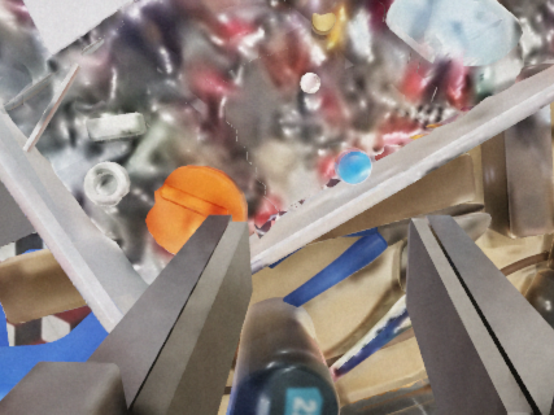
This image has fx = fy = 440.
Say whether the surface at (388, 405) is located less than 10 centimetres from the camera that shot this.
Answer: No
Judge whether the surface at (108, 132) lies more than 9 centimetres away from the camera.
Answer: Yes
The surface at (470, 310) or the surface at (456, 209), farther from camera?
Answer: surface at (456, 209)
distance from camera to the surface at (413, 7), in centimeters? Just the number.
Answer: 11.3
